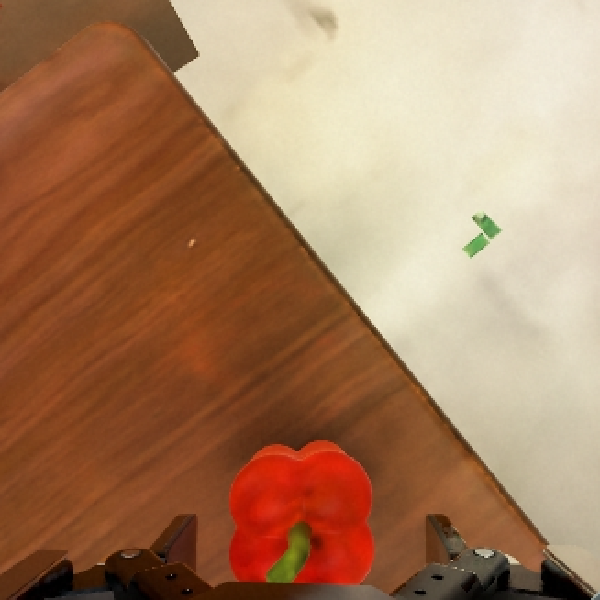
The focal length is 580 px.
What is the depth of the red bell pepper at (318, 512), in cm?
17.5
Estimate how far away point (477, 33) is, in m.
1.02
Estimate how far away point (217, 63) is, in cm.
101.3
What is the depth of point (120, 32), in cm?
23.6
